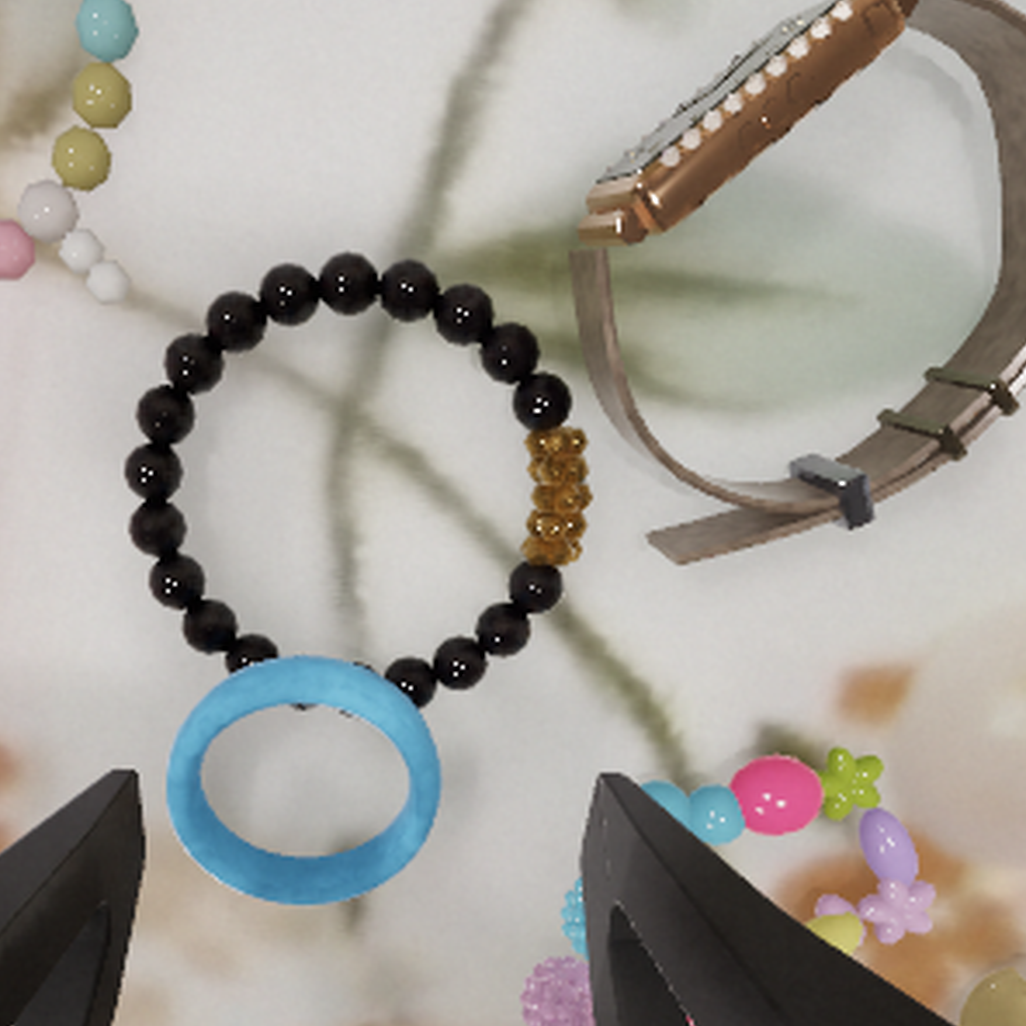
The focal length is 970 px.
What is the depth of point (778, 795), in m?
0.137
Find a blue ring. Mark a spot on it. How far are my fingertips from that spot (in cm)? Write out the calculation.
Where the fingertips would meet: at (364, 812), depth ≈ 11.3 cm
Blue ring: at (306, 875), depth ≈ 14.4 cm
Ahead = object depth - fingertip depth = 14.4 - 11.3 = 3.1 cm
Right of the fingertips ≈ -1.0 cm
Down from the fingertips ≈ 1.6 cm
Straight-line distance = √(ahead² + right² + down²) = √(3.1² + (-1.0)² + 1.6²) = 3.6 cm
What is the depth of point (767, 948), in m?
0.071
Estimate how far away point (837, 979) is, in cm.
6.8
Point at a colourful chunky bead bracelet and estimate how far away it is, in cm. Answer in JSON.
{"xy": [764, 781], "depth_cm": 13.8}
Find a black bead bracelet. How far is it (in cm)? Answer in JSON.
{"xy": [414, 282], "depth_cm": 12.0}
